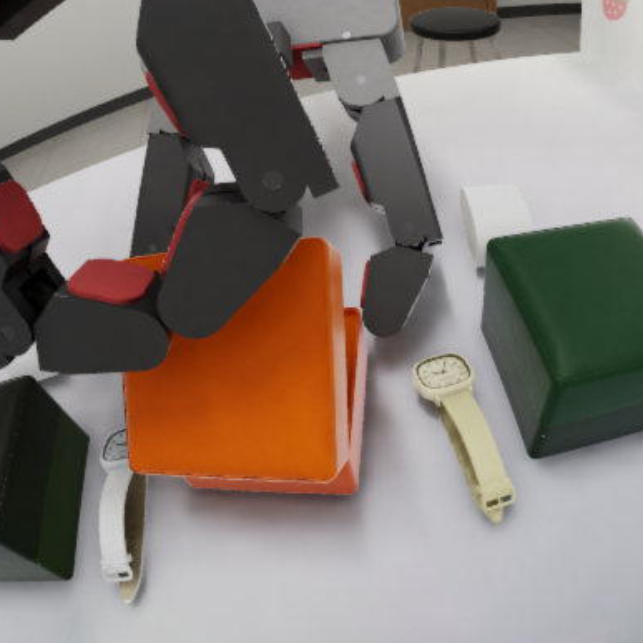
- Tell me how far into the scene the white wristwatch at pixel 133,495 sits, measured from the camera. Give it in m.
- Roughly 0.292 m.
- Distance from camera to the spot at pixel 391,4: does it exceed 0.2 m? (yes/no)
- Yes.
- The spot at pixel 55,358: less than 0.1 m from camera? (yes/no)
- No.
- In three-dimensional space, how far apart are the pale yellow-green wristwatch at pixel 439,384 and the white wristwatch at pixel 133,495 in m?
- Roughly 0.193 m.
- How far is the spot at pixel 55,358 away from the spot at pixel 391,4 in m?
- Roughly 0.275 m.
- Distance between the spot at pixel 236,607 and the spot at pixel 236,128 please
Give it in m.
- Roughly 0.225 m.
